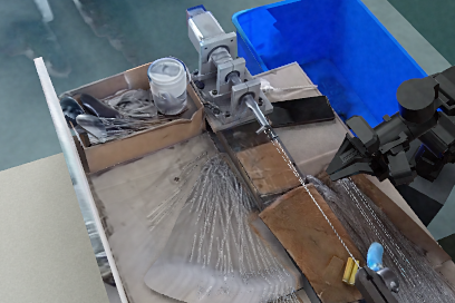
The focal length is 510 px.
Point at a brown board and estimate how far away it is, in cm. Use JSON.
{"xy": [325, 263], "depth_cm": 94.8}
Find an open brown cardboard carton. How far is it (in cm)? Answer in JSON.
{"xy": [185, 130], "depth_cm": 114.9}
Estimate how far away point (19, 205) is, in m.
1.09
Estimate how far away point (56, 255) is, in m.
1.02
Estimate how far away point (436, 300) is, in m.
0.94
